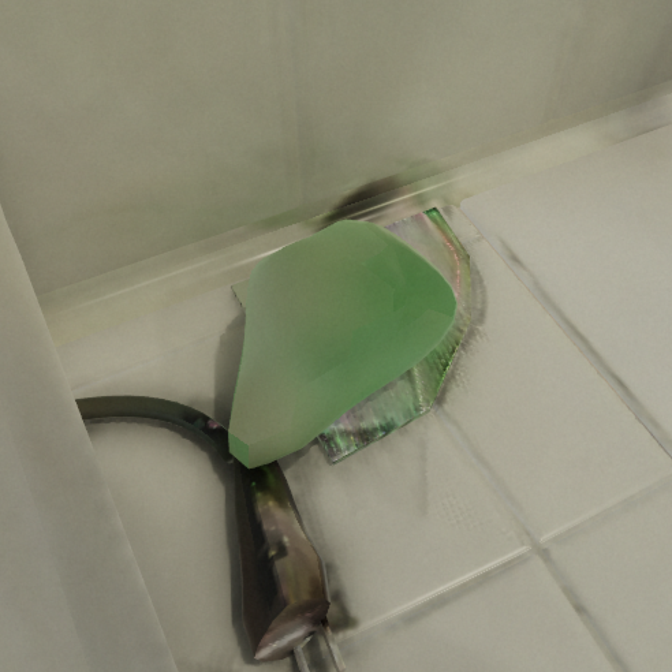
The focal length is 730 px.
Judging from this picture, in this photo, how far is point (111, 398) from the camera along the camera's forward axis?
0.226 m

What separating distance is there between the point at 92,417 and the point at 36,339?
0.247 feet

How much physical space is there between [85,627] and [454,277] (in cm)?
18.2

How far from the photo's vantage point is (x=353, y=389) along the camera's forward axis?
20.1 cm

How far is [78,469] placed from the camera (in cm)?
13.5

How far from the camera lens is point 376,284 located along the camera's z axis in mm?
210

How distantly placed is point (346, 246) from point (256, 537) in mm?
89

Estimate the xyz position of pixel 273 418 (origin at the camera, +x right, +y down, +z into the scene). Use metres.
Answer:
(-0.016, 0.022, 0.191)

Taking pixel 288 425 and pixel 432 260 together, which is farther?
pixel 432 260

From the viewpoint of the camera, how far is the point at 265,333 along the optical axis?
19.6cm

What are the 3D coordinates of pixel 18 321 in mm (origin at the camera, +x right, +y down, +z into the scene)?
(-64, -3, 151)

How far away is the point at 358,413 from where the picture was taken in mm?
226

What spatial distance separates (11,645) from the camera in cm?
9.6

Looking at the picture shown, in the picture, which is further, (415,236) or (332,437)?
(415,236)

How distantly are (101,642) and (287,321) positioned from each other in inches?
4.06

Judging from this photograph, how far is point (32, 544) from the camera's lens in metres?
0.110

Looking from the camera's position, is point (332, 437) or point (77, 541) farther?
point (332, 437)
